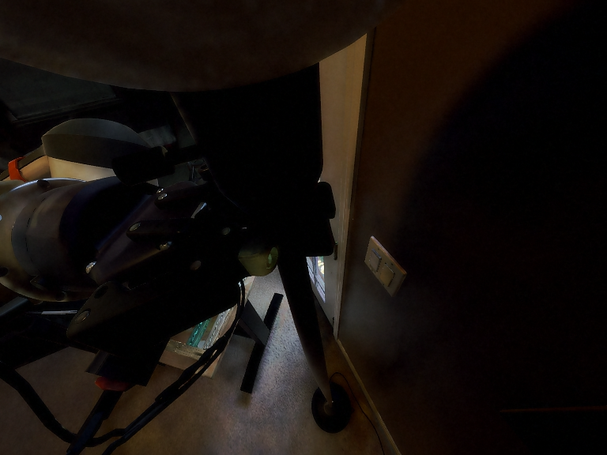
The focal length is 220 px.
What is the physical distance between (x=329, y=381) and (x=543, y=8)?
162.3 cm

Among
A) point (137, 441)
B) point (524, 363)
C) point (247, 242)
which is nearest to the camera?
point (247, 242)

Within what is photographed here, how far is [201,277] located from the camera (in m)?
0.084

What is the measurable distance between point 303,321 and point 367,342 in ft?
3.008

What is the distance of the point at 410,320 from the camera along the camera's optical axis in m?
0.516

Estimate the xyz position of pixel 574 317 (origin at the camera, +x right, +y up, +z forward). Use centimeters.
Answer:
(27.0, -9.0, 21.9)

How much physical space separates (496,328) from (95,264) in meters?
0.441

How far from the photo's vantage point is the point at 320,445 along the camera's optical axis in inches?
46.89

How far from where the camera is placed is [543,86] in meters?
0.178

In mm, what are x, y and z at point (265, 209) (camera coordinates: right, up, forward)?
(-15, 7, 83)

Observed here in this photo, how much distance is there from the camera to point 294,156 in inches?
2.73

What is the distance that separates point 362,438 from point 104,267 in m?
1.621

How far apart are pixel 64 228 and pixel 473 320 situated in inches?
18.50

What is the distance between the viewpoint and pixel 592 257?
190 millimetres

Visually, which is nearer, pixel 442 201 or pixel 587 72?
pixel 587 72

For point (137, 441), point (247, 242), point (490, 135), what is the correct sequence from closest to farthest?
point (247, 242), point (490, 135), point (137, 441)

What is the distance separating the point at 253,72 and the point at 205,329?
109.2 centimetres

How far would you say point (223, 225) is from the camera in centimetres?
10.2

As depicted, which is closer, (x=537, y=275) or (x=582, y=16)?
(x=582, y=16)

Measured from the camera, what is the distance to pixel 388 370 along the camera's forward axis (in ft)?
2.610

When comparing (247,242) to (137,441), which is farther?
(137,441)

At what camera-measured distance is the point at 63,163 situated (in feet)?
0.720

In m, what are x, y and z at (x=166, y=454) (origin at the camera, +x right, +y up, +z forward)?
(-0.764, -1.266, 1.221)
